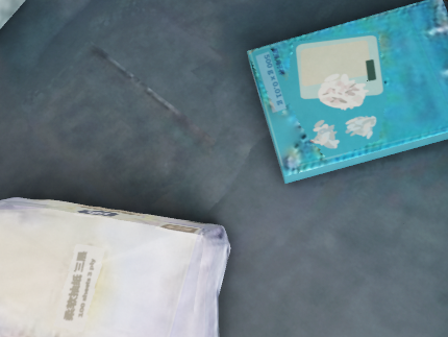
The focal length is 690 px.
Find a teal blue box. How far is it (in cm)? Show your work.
Pixel: (340, 117)
Endpoints: (349, 22), (387, 155)
Size in the image = sqrt((387 - 349)^2 + (155 - 22)^2) = 138 px
True size ≈ 13.2 cm
Depth = focal length * true size / size in the image = 690 * 13.2 / 138 = 66.0 cm
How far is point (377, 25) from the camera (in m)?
0.653
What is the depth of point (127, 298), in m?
0.556
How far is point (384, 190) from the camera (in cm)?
61.8
